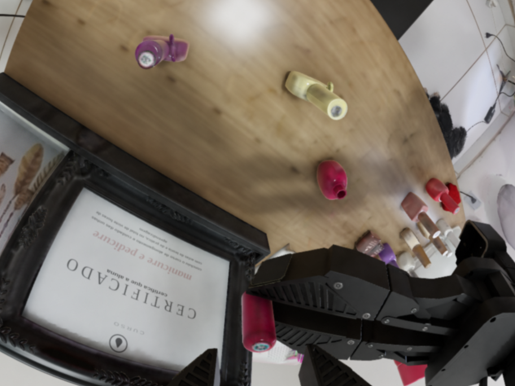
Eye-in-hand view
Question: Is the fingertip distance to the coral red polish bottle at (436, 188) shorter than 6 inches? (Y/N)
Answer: N

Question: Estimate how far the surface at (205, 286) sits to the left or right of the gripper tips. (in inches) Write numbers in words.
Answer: two inches to the left

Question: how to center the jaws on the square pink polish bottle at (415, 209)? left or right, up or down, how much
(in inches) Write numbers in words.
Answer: ten inches to the right / zero inches up

